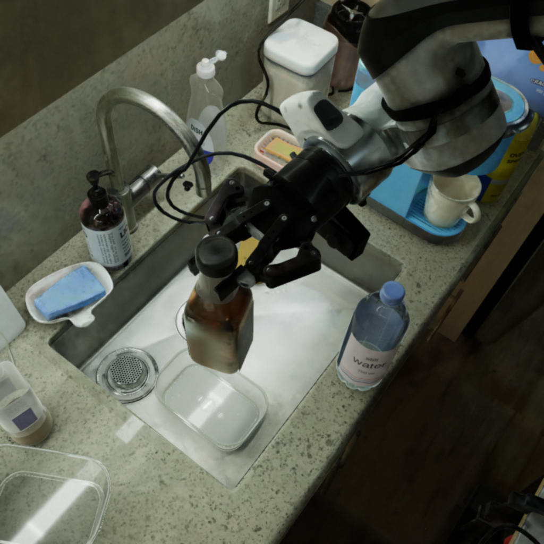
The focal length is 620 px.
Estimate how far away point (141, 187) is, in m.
1.122
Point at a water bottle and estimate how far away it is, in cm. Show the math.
Position in the image: (381, 323)
Opposite edges: (346, 330), (396, 352)
Size in the image = sqrt((396 - 346)^2 + (352 - 330)^2) = 55 px
Actual size ≈ 7.9 cm
Depth = focal length * actual size / size in the image = 620 * 7.9 / 55 = 89.1 cm
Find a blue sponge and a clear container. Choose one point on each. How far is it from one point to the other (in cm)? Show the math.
Blue sponge: at (74, 287), depth ≈ 104.6 cm
Clear container: at (224, 404), depth ≈ 114.7 cm
Offset across the image ≈ 32.9 cm
Depth offset = 114.7 - 104.6 = 10.1 cm
Distance = sqrt(offset across the image^2 + depth offset^2) = sqrt(32.9^2 + 10.1^2) = 34.4 cm
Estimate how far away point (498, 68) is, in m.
1.086
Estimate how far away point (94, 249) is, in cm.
105.8
